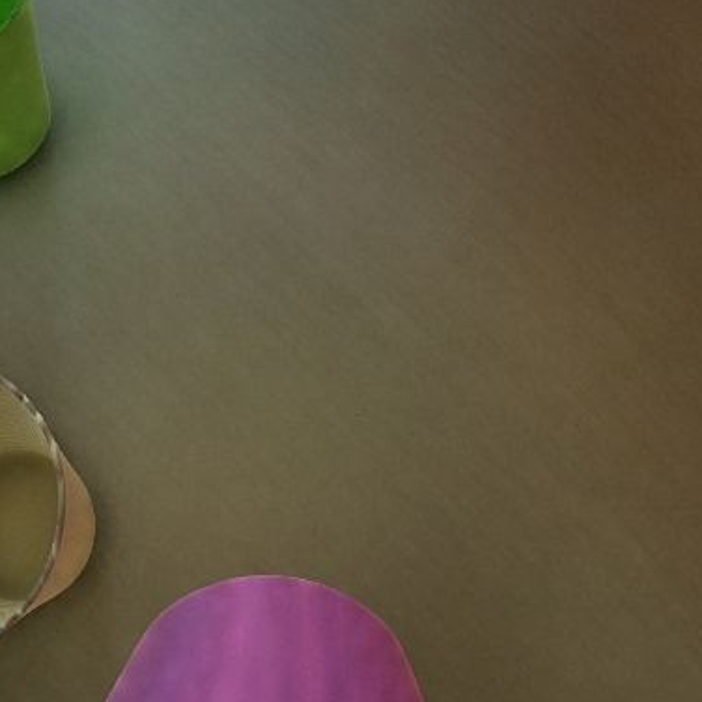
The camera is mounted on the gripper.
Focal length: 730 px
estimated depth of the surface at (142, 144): 29 centimeters
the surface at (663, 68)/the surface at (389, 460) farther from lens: The surface at (663, 68)
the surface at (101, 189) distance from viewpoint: 28 centimeters
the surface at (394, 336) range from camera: 28 centimeters
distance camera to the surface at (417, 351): 28 centimeters
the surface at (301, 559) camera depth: 25 centimeters
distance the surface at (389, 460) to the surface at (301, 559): 5 centimeters
